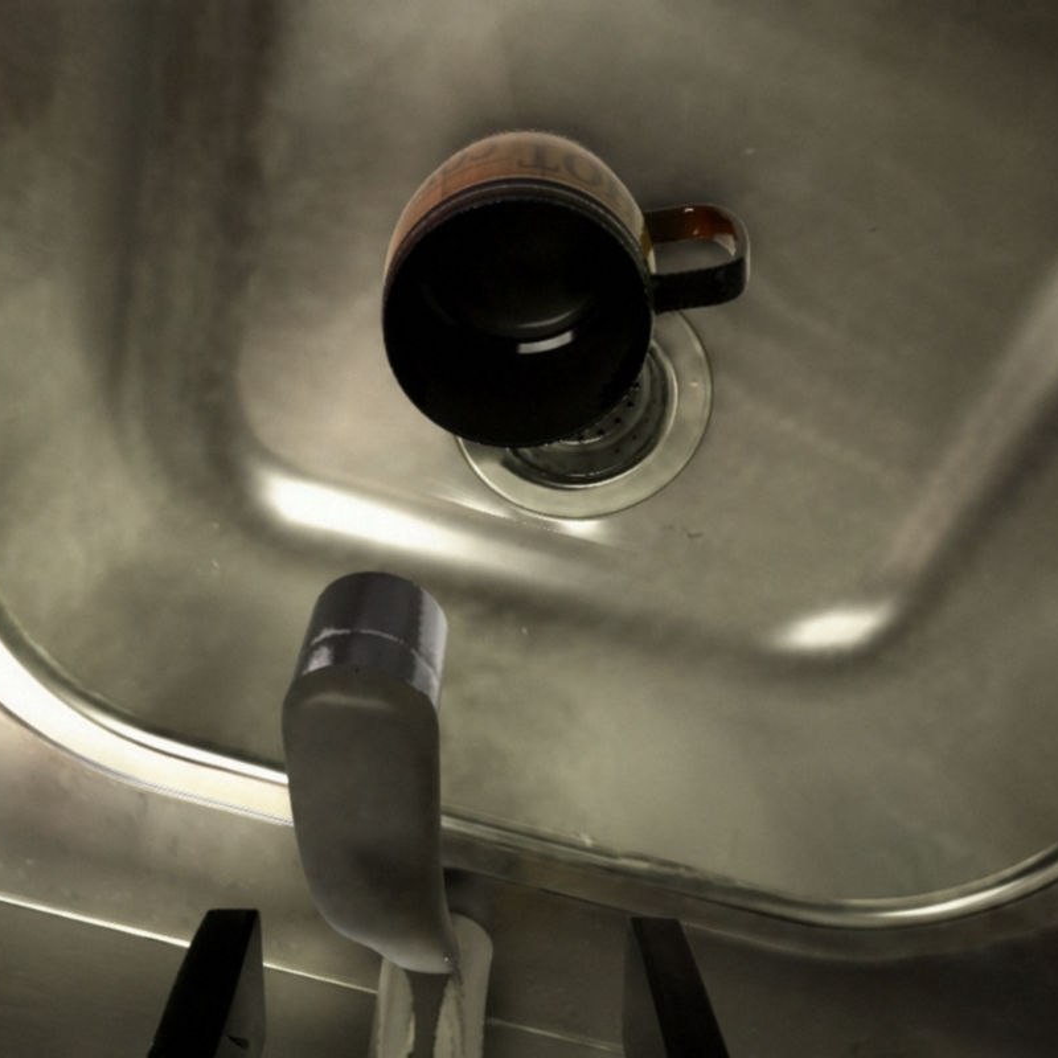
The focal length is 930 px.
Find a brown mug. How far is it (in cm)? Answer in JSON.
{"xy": [470, 329], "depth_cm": 39.5}
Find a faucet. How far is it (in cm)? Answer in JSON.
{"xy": [392, 848], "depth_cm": 15.3}
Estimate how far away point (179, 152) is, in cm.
35.6
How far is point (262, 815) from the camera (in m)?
0.357
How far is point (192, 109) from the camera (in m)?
0.351
